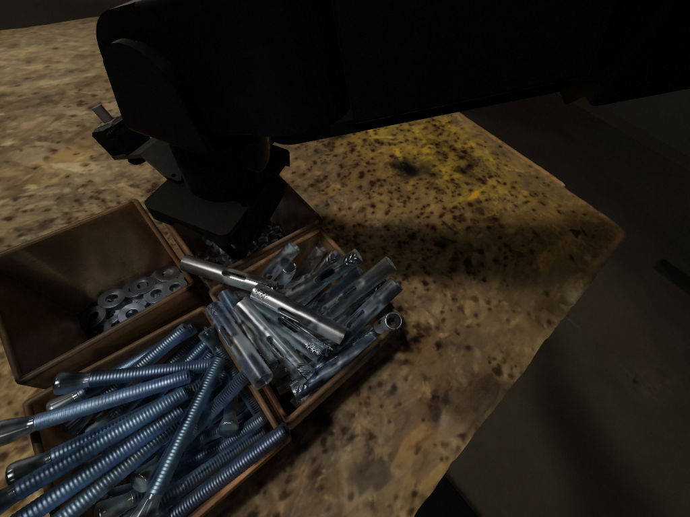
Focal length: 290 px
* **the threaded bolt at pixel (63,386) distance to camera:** 16.1 centimeters
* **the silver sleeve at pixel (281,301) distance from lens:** 19.9 centimeters
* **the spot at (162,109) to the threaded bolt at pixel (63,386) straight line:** 15.9 centimeters
